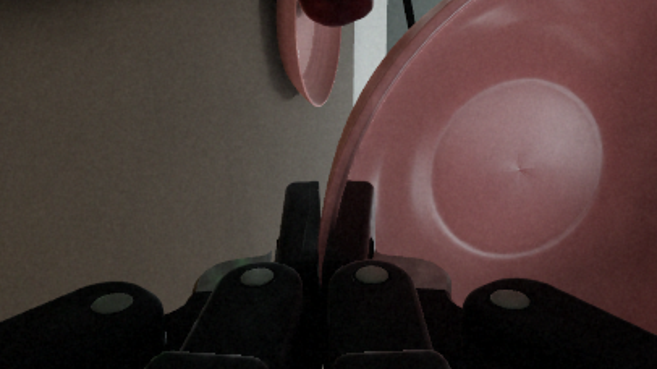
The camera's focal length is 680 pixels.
- far object the pink plate at (303,49) vs pixel (547,229): pink plate at (303,49)
- far object pixel (128,170) vs pixel (348,227): pixel (128,170)
- far object pixel (576,101) vs pixel (505,282): pixel (576,101)
- pixel (442,254) depth (from camera) (mm): 173
- pixel (528,275) camera depth (mm): 180
- pixel (547,229) to the pink plate at (303,49) dist (mm): 625
